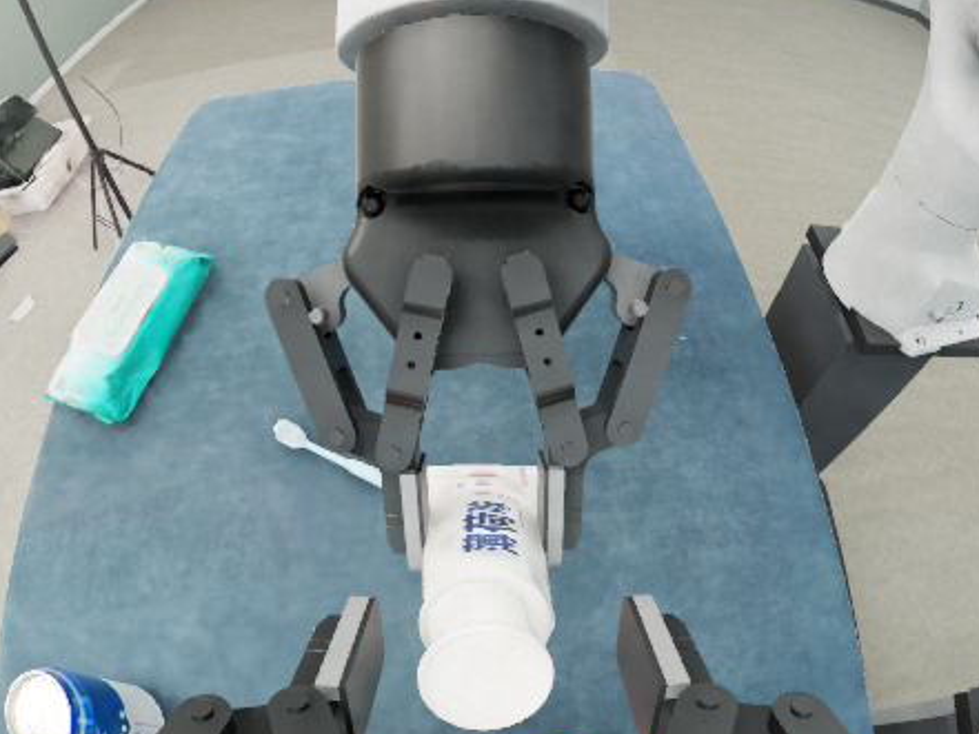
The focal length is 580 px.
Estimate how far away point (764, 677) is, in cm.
34.6
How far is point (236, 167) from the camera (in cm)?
64.8
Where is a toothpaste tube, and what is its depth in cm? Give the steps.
Location: (482, 517)
Opposite edges: (421, 557), (545, 557)
Apparent span = 545 - 421 = 124 px
Actual span ~ 3.9 cm
Depth = focal length * actual span / apparent span = 580 * 3.9 / 124 = 18.2 cm
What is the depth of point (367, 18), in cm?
13.3
